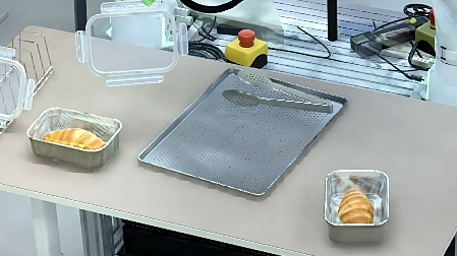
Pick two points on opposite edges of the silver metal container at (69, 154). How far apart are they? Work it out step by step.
Actual size ≈ 19.8 cm
Edge pixels: (28, 128), (118, 147)
Apparent size = sqrt((118 - 28)^2 + (147 - 128)^2) = 92 px
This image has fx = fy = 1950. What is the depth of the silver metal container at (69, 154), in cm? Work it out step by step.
Distance = focal length * actual size / apparent size = 1950 * 19.8 / 92 = 419.7 cm
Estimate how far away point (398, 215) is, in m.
3.974
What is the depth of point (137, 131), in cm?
426.4
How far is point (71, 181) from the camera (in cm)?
411.8
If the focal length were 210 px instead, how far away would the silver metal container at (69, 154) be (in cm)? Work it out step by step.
Distance = focal length * actual size / apparent size = 210 * 19.8 / 92 = 45.2 cm
